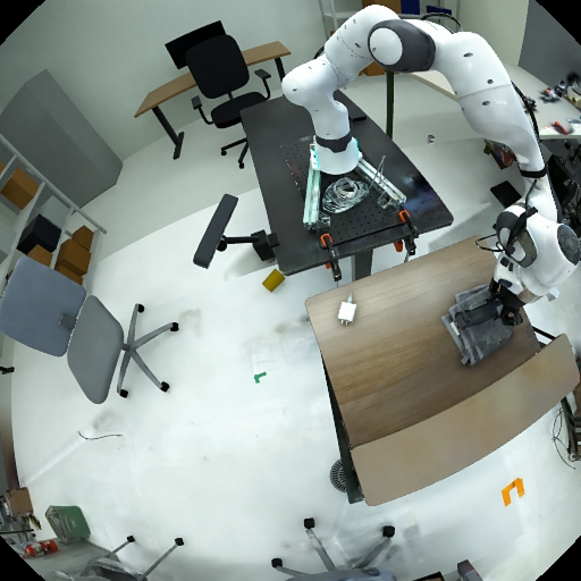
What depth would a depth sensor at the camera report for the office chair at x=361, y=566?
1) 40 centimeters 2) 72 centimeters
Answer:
2) 72 centimeters
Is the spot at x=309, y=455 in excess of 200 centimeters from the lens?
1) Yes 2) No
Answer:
2) No
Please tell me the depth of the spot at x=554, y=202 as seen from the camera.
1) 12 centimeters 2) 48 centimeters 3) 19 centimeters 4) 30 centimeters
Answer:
4) 30 centimeters
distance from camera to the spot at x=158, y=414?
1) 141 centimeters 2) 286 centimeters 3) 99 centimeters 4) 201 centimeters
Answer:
1) 141 centimeters
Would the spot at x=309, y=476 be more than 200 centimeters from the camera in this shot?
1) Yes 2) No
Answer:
2) No
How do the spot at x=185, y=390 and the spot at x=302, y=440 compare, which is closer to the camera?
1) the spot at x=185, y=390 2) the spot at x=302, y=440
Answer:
2) the spot at x=302, y=440
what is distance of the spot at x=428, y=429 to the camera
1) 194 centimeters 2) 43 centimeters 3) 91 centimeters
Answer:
2) 43 centimeters
